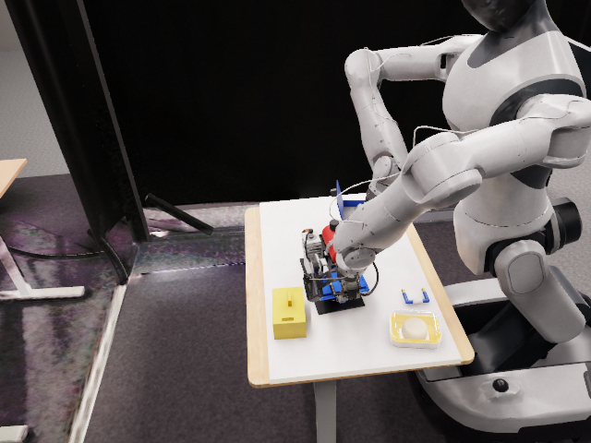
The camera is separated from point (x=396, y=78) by 1.4 m.
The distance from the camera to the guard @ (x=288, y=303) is 1.3 m.
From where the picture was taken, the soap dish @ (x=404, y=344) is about 1.3 m away.
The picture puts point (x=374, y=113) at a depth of 1.4 m.
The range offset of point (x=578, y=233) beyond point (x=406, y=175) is 0.5 m.
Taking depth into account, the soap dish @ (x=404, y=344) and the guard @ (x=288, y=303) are 0.3 m apart.
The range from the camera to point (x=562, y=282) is 1.6 m.
